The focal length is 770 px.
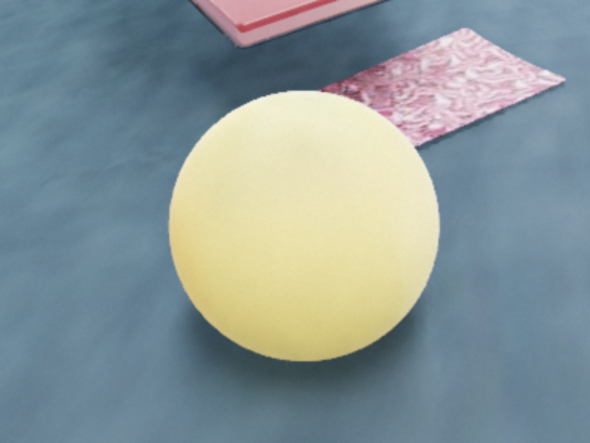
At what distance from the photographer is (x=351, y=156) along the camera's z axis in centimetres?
15.4

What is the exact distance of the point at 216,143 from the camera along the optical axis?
16.3 centimetres

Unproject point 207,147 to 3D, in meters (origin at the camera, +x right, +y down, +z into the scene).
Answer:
(-0.019, -0.016, 0.164)

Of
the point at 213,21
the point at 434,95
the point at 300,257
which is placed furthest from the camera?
the point at 434,95

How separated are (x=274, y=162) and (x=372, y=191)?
0.066 feet

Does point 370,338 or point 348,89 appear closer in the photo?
point 370,338

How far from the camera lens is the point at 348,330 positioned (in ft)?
0.525

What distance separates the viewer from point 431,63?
0.299 metres

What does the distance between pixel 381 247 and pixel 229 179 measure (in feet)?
0.109

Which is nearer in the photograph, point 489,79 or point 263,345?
point 263,345

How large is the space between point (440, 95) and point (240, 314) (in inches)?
6.01

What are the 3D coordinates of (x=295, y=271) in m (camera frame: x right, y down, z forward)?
(0.000, 0.010, 0.151)

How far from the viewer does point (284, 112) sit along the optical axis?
161mm

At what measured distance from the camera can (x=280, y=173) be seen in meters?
0.152

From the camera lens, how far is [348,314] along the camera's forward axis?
15.6 centimetres

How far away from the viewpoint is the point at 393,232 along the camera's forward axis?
6.10 inches
